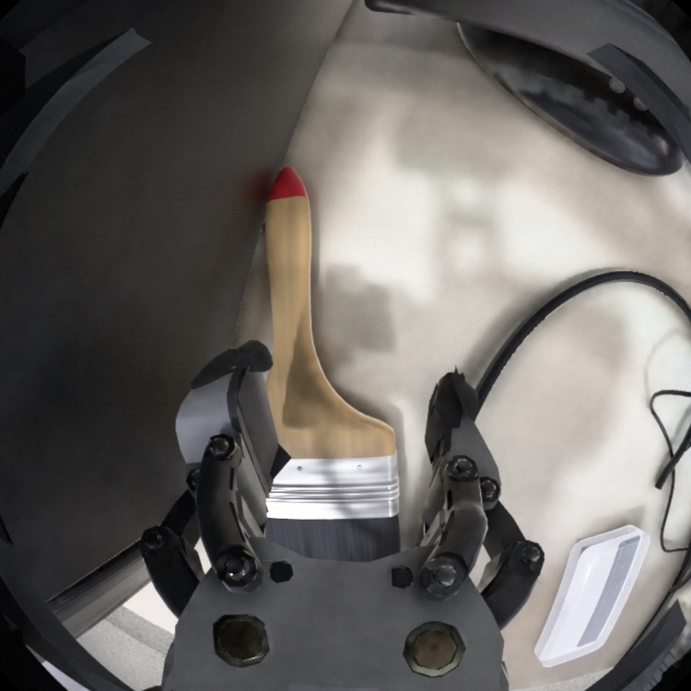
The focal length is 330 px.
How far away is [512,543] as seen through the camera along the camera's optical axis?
2.82 inches

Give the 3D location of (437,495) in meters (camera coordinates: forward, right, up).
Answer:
(0.086, 0.027, -0.044)

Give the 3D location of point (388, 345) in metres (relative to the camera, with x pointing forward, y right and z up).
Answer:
(0.169, 0.022, 0.000)

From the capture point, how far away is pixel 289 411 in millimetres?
156

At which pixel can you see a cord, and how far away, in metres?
[690,435], 0.131 metres

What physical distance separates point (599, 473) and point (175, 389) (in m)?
0.25

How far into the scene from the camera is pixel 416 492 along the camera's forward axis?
166 mm

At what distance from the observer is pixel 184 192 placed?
0.334 feet

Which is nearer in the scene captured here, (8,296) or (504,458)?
(8,296)

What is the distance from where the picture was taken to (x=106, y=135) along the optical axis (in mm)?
59

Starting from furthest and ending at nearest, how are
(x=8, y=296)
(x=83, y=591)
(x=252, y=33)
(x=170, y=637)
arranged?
(x=170, y=637) → (x=252, y=33) → (x=83, y=591) → (x=8, y=296)

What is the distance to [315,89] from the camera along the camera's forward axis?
0.17 meters

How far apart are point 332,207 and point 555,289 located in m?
0.14

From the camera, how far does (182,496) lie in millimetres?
83

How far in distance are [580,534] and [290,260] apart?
9.96 inches

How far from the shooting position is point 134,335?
3.82 inches

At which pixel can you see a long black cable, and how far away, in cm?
(607,278), 14.7 cm

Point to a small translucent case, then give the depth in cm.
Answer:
[576, 615], 13.0 cm

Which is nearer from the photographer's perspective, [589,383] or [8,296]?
[8,296]

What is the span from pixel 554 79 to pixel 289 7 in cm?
17.5
